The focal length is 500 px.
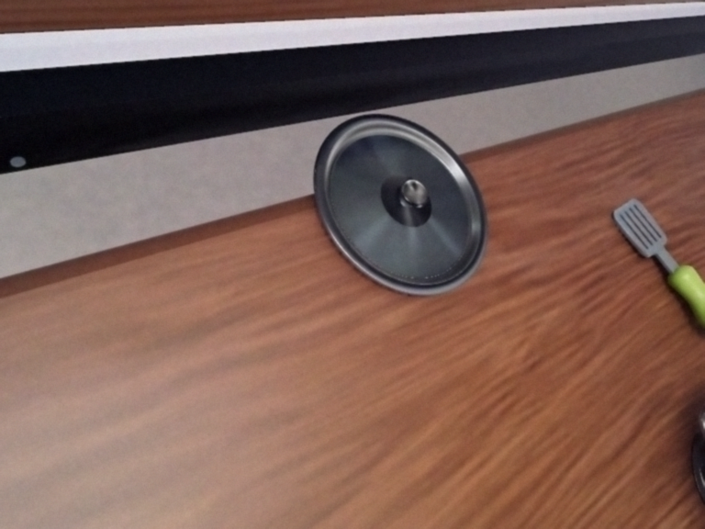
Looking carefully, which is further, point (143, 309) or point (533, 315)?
point (533, 315)

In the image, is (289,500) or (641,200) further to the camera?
(641,200)

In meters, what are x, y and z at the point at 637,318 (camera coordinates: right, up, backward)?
(0.169, -0.032, -0.296)

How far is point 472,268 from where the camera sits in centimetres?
24.7

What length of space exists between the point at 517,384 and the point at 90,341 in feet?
0.604

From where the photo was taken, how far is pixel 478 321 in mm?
242

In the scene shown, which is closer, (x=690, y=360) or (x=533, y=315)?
(x=533, y=315)

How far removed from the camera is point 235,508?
0.551ft

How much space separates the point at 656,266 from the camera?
32.4 centimetres

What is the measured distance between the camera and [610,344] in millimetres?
278

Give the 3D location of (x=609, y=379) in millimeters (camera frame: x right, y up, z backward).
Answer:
(138, -62, -268)

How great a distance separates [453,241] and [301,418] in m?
0.118

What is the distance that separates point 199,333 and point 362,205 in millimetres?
96

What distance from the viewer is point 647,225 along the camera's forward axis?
12.92 inches

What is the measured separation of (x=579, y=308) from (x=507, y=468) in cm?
10.5

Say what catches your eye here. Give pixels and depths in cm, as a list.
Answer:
- slotted spatula (641, 225): 32.5 cm
- gray pot lid (418, 246): 24.0 cm

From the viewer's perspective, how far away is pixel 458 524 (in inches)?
7.89

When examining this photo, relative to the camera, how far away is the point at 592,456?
0.243 metres
